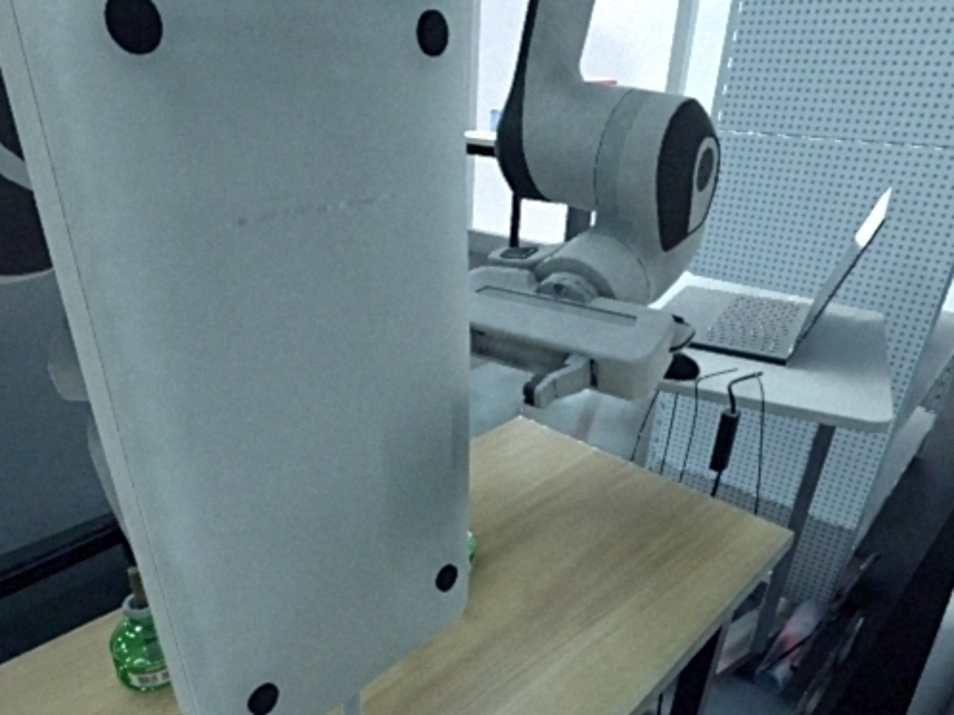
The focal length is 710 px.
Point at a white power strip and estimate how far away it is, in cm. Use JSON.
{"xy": [309, 142], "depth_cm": 13.1}
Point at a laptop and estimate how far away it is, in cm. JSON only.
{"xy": [776, 338], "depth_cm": 104.6}
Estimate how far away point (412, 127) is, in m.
0.147
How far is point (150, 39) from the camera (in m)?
0.104
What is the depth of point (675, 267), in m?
0.603
